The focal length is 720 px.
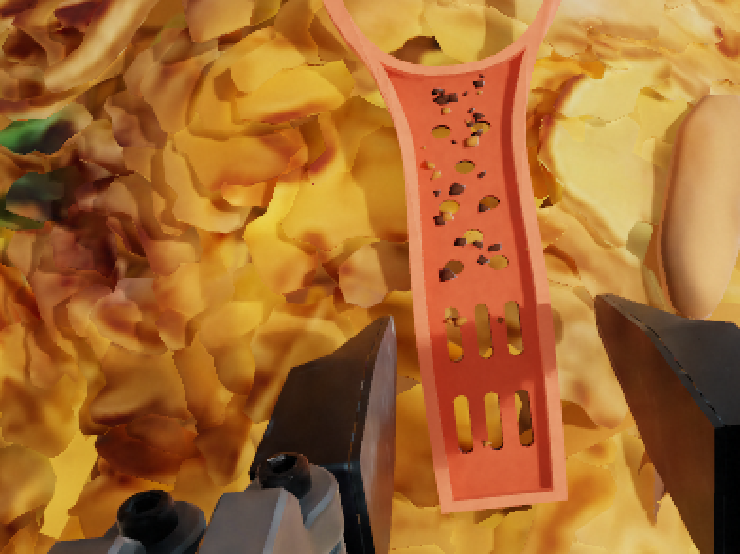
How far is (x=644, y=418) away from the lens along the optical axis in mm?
105

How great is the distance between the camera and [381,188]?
150 millimetres

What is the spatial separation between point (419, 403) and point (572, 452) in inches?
1.27

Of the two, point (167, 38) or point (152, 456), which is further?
point (152, 456)

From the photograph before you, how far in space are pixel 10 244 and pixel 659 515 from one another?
18.9cm

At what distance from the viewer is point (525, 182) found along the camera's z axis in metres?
0.138

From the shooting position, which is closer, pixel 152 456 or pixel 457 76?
pixel 457 76

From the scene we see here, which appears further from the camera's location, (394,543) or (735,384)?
(394,543)

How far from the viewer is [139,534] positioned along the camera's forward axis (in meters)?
0.068

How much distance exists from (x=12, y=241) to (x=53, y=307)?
1.11 inches

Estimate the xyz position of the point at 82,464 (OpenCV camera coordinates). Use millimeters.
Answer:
(-85, 55, 219)

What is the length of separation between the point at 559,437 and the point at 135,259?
0.121 m

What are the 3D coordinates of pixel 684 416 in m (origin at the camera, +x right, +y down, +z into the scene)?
(0.038, 0.017, 0.085)

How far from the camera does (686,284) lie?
5.49 inches

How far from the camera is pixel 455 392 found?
141mm

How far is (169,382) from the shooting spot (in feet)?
0.612

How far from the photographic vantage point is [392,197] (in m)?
0.149

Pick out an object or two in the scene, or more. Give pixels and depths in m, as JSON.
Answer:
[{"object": "carrot offcut", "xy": [712, 169], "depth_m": 0.149}, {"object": "red peeler", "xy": [500, 469], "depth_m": 0.140}]
